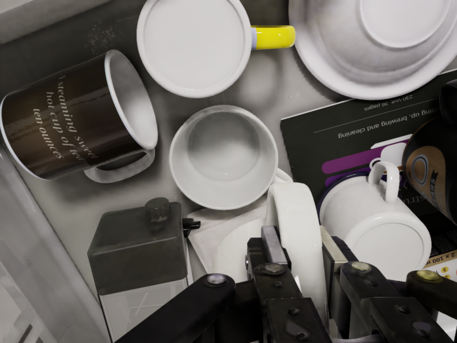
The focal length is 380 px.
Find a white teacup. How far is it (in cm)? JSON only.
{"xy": [226, 173], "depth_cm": 39.6}
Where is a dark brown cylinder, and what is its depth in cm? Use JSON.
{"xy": [68, 121], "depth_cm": 29.3}
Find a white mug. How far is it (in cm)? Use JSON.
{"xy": [168, 38], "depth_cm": 26.3}
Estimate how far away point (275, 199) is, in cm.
15.5
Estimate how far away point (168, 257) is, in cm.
35.3
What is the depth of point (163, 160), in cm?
39.8
